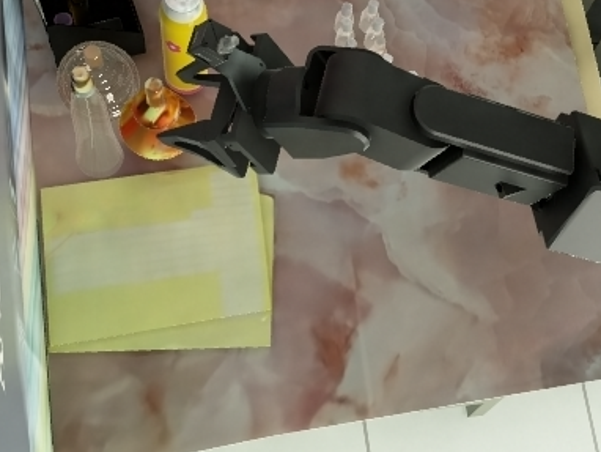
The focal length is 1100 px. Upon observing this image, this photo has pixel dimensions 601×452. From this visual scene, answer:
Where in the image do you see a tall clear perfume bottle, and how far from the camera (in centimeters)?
(103, 148), 116.7 centimeters

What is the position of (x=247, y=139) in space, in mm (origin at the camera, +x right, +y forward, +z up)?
(-42, 903, 70)

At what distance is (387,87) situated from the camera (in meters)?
0.869

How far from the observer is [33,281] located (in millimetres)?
1115

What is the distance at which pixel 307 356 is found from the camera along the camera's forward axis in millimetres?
1164

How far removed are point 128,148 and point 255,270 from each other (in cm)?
19.7

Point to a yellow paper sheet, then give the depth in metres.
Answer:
(208, 329), 1.165 metres

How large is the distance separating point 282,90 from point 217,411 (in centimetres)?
39.8

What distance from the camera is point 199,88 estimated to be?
125.9cm

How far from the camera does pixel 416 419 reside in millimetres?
1877

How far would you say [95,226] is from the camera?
1.194 meters

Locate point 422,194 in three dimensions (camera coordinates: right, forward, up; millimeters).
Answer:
(138, 1240, 35)

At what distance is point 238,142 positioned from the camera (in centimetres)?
89.1

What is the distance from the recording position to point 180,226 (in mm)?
1201

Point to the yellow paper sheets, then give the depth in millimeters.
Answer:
[132,266], 1181 millimeters
